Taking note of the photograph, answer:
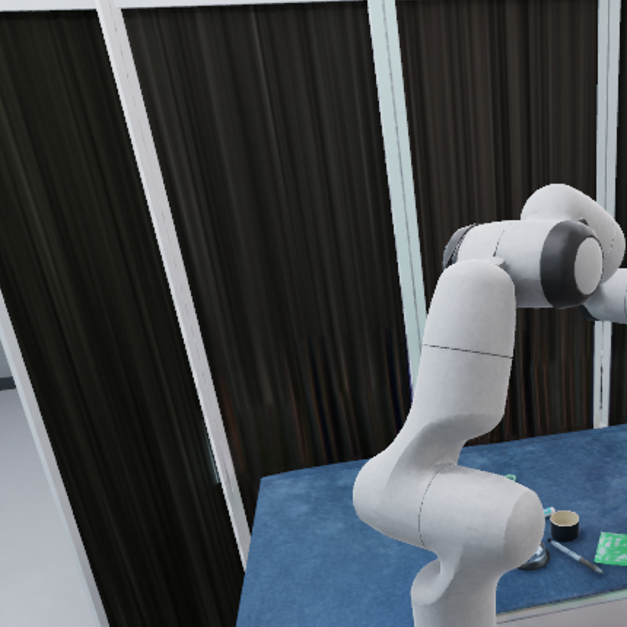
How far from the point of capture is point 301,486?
1594 mm

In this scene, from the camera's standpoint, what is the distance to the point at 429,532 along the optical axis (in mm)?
726

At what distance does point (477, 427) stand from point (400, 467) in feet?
0.344

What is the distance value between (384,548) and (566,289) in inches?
29.65

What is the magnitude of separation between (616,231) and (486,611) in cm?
55.1

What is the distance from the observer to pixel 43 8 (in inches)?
60.83

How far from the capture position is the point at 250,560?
1329 mm

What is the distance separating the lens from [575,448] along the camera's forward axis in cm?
154.0

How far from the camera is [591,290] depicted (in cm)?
75.9

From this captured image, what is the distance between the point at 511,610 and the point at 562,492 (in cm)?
40.5

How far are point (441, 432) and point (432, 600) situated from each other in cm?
21.4

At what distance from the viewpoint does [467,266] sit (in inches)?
29.68

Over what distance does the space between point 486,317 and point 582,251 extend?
0.461ft

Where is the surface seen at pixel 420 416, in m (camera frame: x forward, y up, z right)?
(0.753, -0.118, 0.121)

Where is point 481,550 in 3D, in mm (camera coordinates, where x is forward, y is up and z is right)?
(682, -260, 180)

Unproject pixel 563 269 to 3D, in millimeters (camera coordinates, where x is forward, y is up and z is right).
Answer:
(734, 55, 284)

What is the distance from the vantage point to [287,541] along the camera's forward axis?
1.370 m

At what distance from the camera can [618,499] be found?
128.8cm
